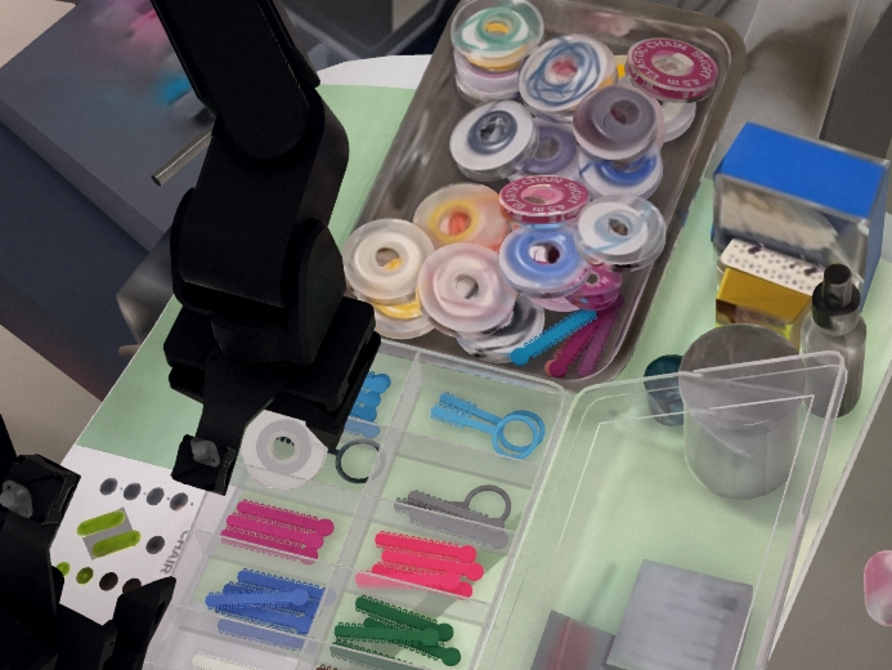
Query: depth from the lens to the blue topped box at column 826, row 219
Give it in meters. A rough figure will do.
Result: 1.4 m
